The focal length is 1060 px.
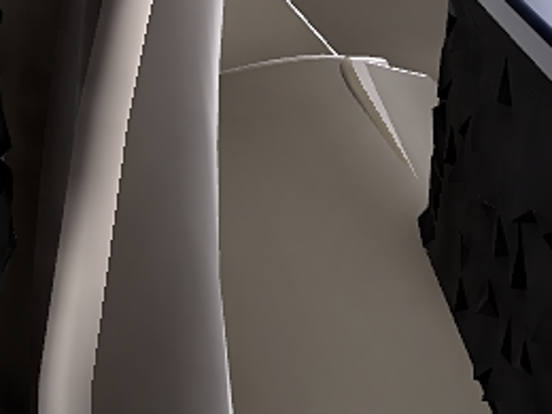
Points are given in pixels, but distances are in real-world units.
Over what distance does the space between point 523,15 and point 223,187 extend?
13.2cm

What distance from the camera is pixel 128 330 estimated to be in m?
0.073

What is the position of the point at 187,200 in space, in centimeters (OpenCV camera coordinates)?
(-0.7, -0.1, 8.5)

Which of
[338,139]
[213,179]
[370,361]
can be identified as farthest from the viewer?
[338,139]

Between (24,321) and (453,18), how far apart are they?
0.128 metres

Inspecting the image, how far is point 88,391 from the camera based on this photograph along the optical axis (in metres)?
0.069

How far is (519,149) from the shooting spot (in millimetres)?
68

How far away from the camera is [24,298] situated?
0.194 meters

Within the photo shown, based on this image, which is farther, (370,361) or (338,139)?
(338,139)

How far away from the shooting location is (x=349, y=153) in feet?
0.721

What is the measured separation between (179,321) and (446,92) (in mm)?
29

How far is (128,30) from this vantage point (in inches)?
2.88

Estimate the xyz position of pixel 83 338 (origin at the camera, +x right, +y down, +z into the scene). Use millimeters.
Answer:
(-13, 9, 69)

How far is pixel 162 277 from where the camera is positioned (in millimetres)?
79

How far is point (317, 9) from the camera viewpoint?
275mm

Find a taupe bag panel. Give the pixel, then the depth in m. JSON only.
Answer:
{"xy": [124, 88], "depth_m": 0.073}
